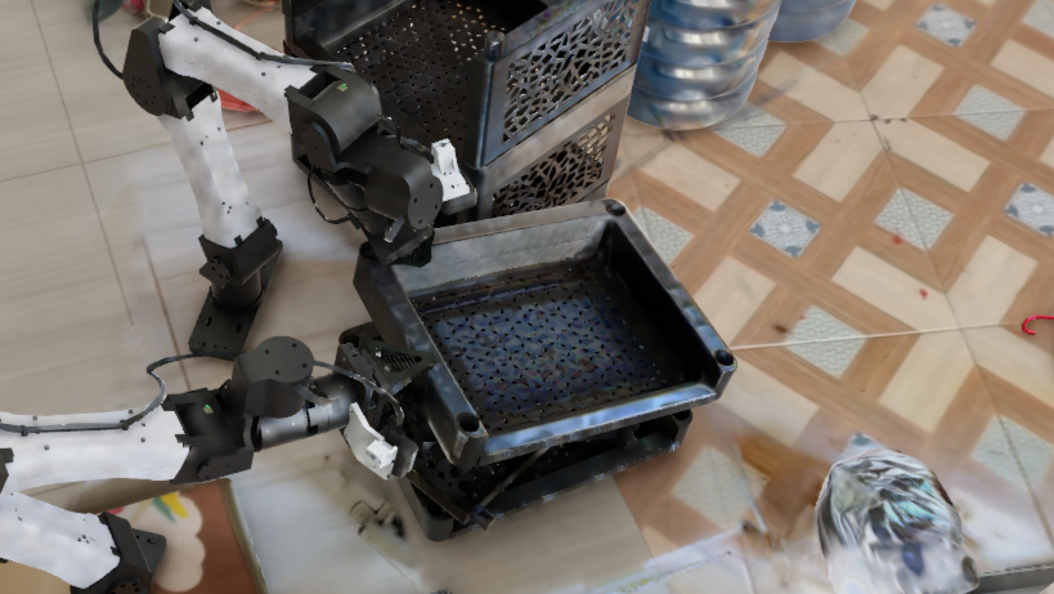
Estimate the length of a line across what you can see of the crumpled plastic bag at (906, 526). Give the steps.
Real size ≈ 16.4 cm
Edges: (821, 556), (956, 510)
Apparent size = √((956 - 821)² + (556 - 510)²) = 143 px
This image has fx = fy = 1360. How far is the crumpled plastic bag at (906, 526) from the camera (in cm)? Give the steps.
Distance = focal length · real size / apparent size = 1360 · 16.4 / 143 = 156.0 cm
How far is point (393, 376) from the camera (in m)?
1.38
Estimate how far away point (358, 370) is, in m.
1.37
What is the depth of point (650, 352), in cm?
162.3
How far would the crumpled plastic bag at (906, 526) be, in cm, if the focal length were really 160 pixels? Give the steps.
Distance = focal length · real size / apparent size = 160 · 16.4 / 143 = 18.3 cm
